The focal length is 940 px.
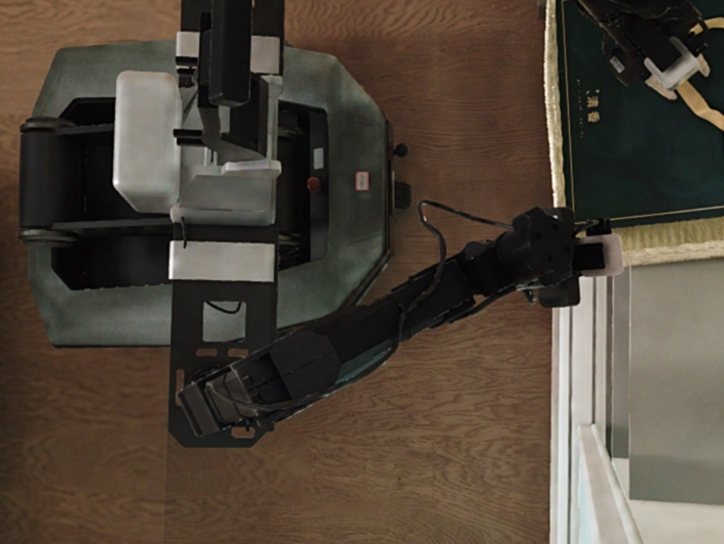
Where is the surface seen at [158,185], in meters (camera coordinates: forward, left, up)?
(1.180, 0.256, 0.109)

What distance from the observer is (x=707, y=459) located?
3.784ft

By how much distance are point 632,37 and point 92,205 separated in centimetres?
109.2

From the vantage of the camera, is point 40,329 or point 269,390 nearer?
point 269,390

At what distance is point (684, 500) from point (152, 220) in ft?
2.86

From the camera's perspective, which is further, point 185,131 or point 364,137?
point 364,137

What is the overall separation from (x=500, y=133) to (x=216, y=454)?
0.83 metres

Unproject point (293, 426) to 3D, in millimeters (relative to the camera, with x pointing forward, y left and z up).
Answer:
(1806, 132, -299)

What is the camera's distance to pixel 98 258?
1.74 m

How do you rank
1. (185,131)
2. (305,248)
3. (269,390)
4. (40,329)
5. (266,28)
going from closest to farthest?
(269,390) < (185,131) < (266,28) < (305,248) < (40,329)

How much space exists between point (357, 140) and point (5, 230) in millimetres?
867

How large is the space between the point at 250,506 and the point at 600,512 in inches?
45.39

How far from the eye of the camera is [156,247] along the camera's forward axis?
171.9 centimetres

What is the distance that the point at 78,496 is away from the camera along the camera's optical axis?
189.4 centimetres

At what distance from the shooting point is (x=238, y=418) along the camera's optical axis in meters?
1.03

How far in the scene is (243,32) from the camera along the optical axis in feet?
2.69

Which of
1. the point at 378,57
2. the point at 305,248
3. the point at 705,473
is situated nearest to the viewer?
the point at 705,473

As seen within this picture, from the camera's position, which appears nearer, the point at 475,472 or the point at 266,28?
the point at 266,28

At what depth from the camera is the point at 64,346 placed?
164.3 centimetres

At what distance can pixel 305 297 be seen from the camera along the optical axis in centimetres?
154.3

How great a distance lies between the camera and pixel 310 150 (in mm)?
1590

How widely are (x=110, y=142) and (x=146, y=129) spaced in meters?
0.45

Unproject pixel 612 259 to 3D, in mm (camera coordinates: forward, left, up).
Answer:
(956, -256, 13)
